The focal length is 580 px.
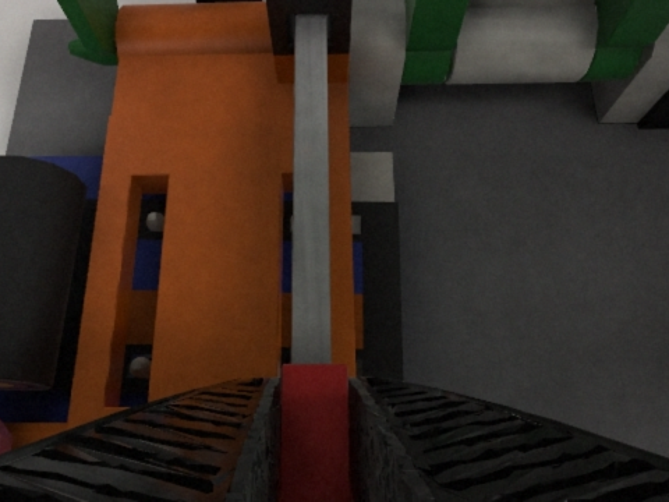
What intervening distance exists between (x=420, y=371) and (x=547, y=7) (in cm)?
9.8

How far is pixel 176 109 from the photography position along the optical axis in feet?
0.469

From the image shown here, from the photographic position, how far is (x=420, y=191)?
0.559ft

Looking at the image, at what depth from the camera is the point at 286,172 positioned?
5.41 inches

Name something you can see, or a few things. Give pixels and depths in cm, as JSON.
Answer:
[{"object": "long grey rod", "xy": [311, 165], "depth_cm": 11.3}]

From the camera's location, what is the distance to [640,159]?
17.4 cm

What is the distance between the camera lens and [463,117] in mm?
179

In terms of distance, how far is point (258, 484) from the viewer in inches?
2.04

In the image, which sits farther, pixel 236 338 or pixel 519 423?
pixel 236 338

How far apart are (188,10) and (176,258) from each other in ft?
0.221

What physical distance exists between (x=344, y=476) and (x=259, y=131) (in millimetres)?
95

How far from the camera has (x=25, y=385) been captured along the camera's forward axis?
0.119 metres

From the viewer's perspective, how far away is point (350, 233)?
0.434 ft

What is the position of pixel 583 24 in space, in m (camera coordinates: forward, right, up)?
(0.149, 0.062, 0.057)

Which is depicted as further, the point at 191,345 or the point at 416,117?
the point at 416,117

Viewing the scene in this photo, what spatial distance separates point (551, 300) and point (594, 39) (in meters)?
0.068

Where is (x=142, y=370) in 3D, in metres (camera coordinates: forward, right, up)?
(0.128, -0.043, -0.027)

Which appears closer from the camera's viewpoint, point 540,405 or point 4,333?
point 4,333
